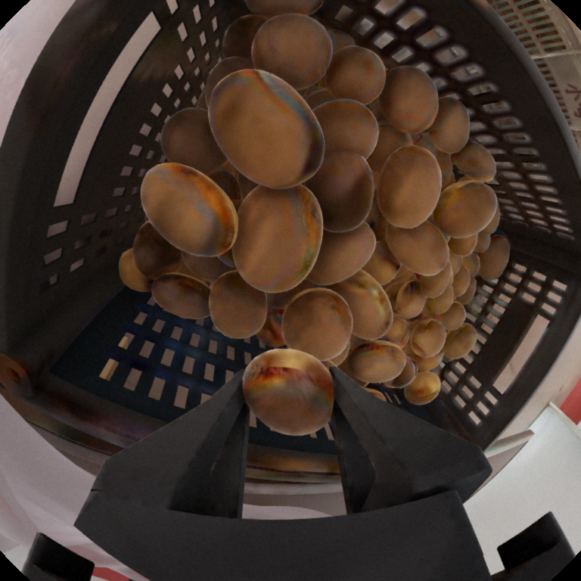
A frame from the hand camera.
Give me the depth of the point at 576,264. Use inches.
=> 7.9 inches
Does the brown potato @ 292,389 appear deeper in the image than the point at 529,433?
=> No
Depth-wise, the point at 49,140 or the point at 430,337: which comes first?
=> The point at 49,140
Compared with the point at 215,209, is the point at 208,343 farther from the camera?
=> Yes
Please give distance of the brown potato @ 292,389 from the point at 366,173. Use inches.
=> 4.8 inches
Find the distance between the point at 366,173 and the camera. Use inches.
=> 5.5 inches
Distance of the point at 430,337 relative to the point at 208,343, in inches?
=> 9.4 inches
